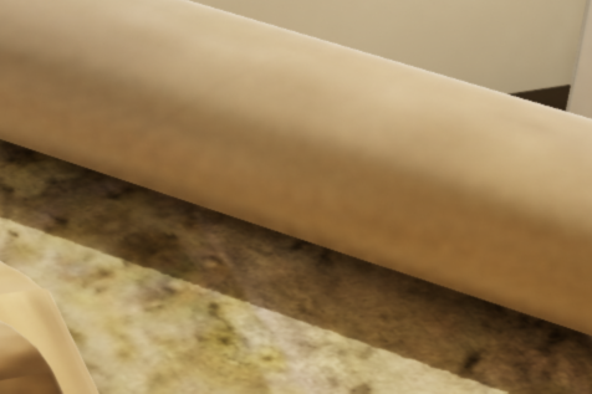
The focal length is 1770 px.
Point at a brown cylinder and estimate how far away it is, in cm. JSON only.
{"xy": [427, 162], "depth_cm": 38.0}
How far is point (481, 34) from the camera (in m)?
2.119
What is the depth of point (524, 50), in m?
2.165
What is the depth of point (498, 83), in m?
2.170
